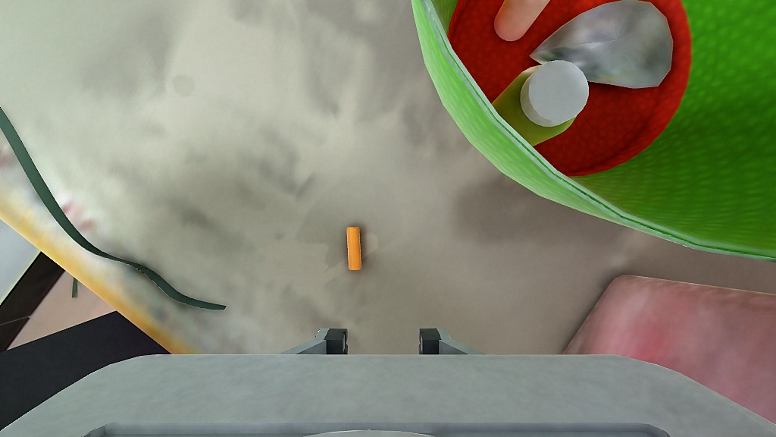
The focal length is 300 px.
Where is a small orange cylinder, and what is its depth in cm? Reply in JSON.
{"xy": [355, 262], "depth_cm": 30.0}
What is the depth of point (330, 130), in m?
0.31
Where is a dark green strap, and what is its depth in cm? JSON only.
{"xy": [52, 205], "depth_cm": 31.1}
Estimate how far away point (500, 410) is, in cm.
8.2
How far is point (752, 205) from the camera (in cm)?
18.1
